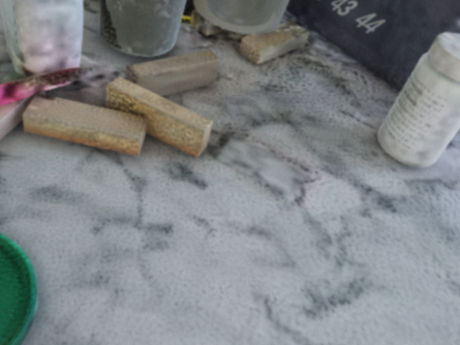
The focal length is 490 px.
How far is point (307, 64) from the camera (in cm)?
46.1
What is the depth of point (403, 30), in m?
0.434
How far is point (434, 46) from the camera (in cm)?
33.7
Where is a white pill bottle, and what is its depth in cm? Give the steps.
Position in the image: (422, 138)
Endpoints: (398, 96), (457, 130)
Size in pixels = sqrt((457 - 398)^2 + (130 - 96)^2) = 68 px
Real size ≈ 4.9 cm
Depth = focal length * real size / size in pixels = 490 * 4.9 / 68 = 35.3 cm
